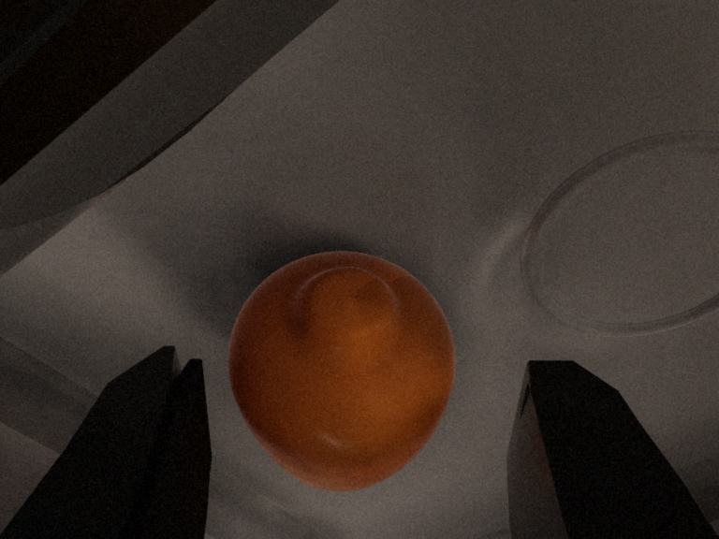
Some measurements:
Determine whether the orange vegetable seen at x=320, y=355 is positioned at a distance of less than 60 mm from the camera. No.
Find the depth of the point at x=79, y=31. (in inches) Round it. 12 in.
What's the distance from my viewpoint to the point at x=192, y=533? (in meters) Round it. 0.09 m.
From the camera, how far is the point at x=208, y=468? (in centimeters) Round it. 10 cm.
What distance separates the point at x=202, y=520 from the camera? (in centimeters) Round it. 10 cm.
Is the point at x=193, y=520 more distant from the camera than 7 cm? Yes.
